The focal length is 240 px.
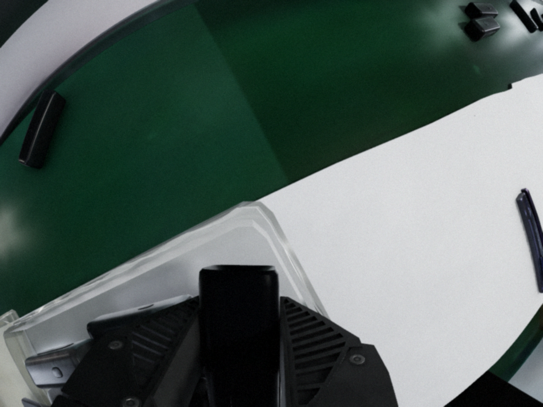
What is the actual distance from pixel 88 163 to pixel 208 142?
0.462 feet

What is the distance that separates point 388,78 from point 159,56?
0.841 feet

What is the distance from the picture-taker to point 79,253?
0.201 meters

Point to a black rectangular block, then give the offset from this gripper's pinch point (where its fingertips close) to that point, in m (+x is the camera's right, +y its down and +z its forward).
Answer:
[480, 33], offset (0.331, -0.315, 0.100)

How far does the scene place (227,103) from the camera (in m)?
0.215

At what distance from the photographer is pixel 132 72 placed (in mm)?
219

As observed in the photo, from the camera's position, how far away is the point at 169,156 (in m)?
0.210

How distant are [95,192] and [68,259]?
8.7cm

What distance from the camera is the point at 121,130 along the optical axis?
0.698 ft

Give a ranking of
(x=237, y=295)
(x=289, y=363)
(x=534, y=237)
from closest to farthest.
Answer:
1. (x=289, y=363)
2. (x=237, y=295)
3. (x=534, y=237)

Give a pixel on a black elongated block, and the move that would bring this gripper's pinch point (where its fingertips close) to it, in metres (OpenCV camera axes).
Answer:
[45, 106], offset (-0.255, -0.171, 0.078)

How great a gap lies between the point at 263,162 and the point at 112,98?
0.191 metres

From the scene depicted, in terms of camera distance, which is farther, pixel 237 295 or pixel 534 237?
pixel 534 237

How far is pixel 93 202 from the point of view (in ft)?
0.675

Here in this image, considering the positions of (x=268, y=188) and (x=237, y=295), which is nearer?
(x=237, y=295)

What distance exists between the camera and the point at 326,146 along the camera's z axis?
21.2 cm

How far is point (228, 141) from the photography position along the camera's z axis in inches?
8.33

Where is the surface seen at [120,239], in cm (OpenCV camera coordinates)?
(-14.6, 3.5, 20.3)

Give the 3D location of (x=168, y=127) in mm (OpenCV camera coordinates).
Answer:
(-99, -73, 213)
